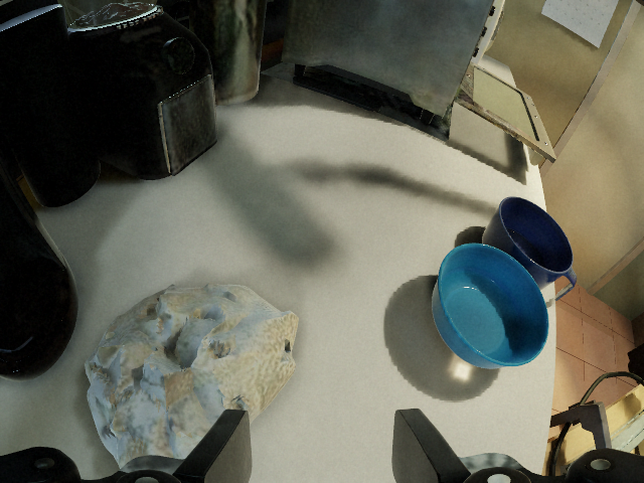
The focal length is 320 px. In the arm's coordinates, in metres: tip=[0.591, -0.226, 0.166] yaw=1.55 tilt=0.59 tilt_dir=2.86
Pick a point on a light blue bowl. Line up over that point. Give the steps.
Light blue bowl: at (514, 330)
Where the gripper would land: (288, 451)
Gap right in the image ≈ 0.204 m
Gap up in the image ≈ 0.091 m
Image right, in the arm's axes = (cos(yaw), sin(yaw)) = (cos(1.55), sin(1.55)) = (0.021, 1.000)
Image up, in the arm's axes = (-sin(yaw), cos(yaw)) = (-1.000, 0.021)
Move = gap right × image right + gap up × image up = 0.204 × (0.021, 1.000) + 0.091 × (-1.000, 0.021) = (-0.087, 0.206) m
Target = tip + move = (0.591, -0.226) + (-0.087, 0.206) = (0.504, -0.020) m
Length of the move = √((-0.087)² + 0.206²) = 0.224 m
Lined up to begin with (within 0.02 m)? 0.224 ≥ 0.02, so no
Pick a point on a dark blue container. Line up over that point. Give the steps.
Dark blue container: at (521, 217)
Where the gripper would land: (288, 451)
Gap right in the image ≈ 0.265 m
Gap up in the image ≈ 0.232 m
Image right, in the arm's axes = (cos(yaw), sin(yaw)) = (cos(1.55), sin(1.55)) = (0.021, 1.000)
Image up, in the arm's axes = (-sin(yaw), cos(yaw)) = (-1.000, 0.021)
Move = gap right × image right + gap up × image up = 0.265 × (0.021, 1.000) + 0.232 × (-1.000, 0.021) = (-0.226, 0.270) m
Target = tip + move = (0.591, -0.226) + (-0.226, 0.270) = (0.365, 0.044) m
Length of the move = √((-0.226)² + 0.270²) = 0.352 m
Lined up to begin with (within 0.02 m)? 0.352 ≥ 0.02, so no
